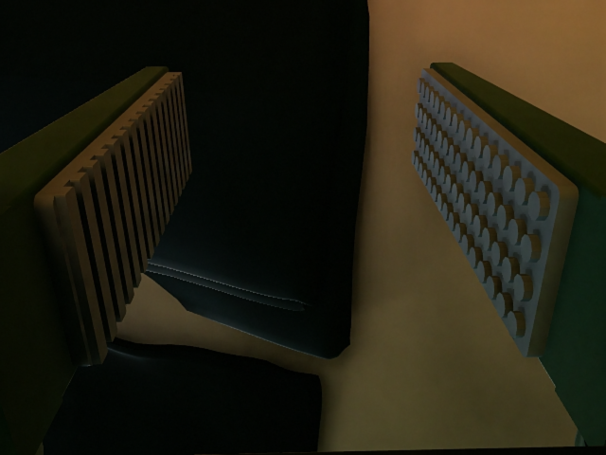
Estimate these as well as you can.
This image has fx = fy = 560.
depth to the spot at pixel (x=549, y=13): 13.0 centimetres
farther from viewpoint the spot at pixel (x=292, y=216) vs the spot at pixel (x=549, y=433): The spot at pixel (x=549, y=433)
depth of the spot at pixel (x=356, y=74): 14.4 centimetres
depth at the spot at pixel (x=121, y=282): 7.5 centimetres
